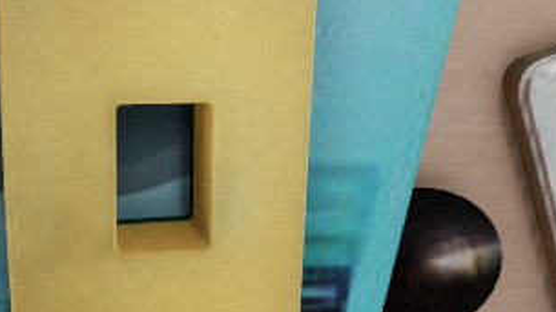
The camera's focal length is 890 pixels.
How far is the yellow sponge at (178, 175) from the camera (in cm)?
19.3
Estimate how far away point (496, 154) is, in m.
0.340
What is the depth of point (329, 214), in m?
0.231
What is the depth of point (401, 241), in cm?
29.2
